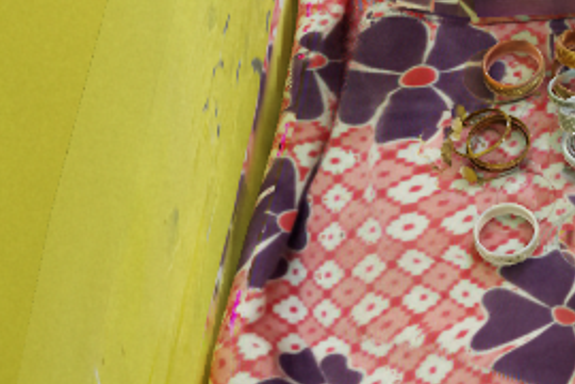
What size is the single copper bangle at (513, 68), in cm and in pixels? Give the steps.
Physical size ≈ 6.8 cm
Opposite edges: (481, 68), (545, 68)
Size in pixels = 545 − 481 = 64 px
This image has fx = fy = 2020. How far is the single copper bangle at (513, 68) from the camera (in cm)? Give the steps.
Distance = focal length × physical size / size in pixels = 2020 × 6.8 / 64 = 214.6 cm
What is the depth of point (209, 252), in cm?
193.6
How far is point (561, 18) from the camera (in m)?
2.134
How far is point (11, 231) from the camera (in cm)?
143.3
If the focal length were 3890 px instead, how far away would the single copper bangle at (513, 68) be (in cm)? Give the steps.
Distance = focal length × physical size / size in pixels = 3890 × 6.8 / 64 = 413.3 cm
